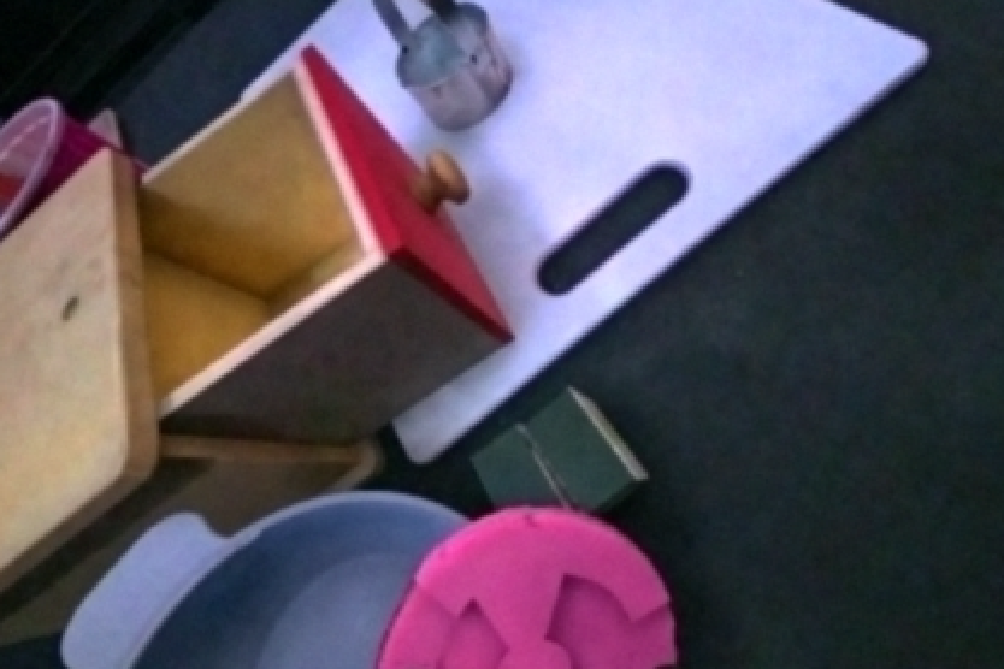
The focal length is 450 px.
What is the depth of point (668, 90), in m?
0.215
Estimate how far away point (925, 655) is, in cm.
12.7
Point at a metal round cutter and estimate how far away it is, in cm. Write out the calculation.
Pixel: (470, 83)
Edges: (395, 62), (485, 17)
Apparent size = √((485 − 395)² + (62 − 17)²) = 101 px
Actual size ≈ 5.6 cm
Distance = focal length × actual size ÷ apparent size = 450 × 5.6 ÷ 101 = 25.0 cm
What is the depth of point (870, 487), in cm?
14.4
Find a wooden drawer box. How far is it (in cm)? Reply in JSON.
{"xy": [251, 302], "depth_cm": 25.3}
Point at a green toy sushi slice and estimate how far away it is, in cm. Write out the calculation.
Pixel: (574, 460)
Edges: (548, 404), (620, 500)
Apparent size = √((620 − 548)² + (500 − 404)²) = 120 px
Actual size ≈ 3.8 cm
Distance = focal length × actual size ÷ apparent size = 450 × 3.8 ÷ 120 = 14.2 cm
